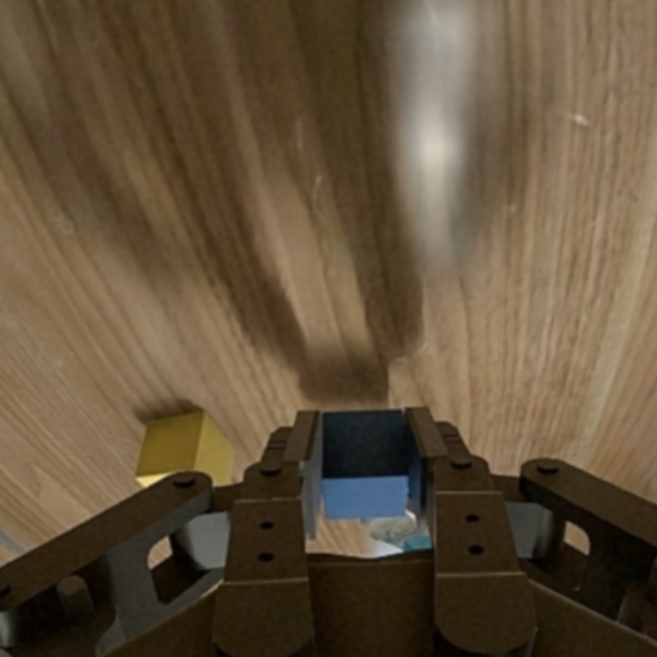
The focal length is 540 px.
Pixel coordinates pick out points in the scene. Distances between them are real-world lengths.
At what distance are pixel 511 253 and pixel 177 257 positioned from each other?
3.67 inches

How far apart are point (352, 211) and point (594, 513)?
0.297 ft

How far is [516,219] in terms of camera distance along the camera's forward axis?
13.5cm

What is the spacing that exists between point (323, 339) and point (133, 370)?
0.07 meters

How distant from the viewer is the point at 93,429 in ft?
0.68

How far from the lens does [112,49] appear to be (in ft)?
0.34

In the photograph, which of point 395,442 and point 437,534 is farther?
point 395,442

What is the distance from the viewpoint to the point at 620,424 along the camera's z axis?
203 millimetres

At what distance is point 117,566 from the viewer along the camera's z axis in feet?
0.28

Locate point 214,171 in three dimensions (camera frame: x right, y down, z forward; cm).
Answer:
(-2.8, -3.9, 12.7)

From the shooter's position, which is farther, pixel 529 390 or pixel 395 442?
pixel 529 390

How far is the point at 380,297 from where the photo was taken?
155 millimetres

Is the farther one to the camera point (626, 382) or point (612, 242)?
point (626, 382)

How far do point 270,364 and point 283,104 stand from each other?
8.8 centimetres

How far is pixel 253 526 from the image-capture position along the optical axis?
83 millimetres

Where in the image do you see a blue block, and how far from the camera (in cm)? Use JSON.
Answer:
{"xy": [370, 456], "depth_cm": 15.2}

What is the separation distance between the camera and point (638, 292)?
15.2cm

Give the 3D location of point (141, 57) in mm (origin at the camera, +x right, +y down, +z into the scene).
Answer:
(-42, -61, 105)
